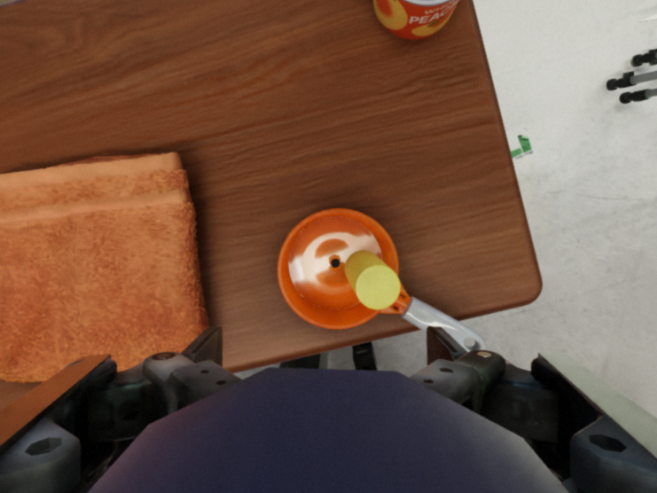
Operator: Figure out whether the yellow block at <379, 290> or the spot at pixel <393, 45> is nearer the camera.
Robot: The yellow block at <379, 290>
Operator: Out of the spot at pixel <188, 479> and the spot at pixel <246, 294>, which one is the farther away?
Robot: The spot at pixel <246, 294>
Operator: How far do you reckon the yellow block at <379, 290> is from the spot at pixel <188, 479>? Roughly is fine.
Robot: 23 centimetres
Operator: Checking: how far is the spot at pixel <448, 393> from my camera right now? Roughly is fine.
Robot: 9 centimetres
Operator: Guess how far the spot at pixel <302, 323> is from the lens. Roughly is fine.
Robot: 33 centimetres
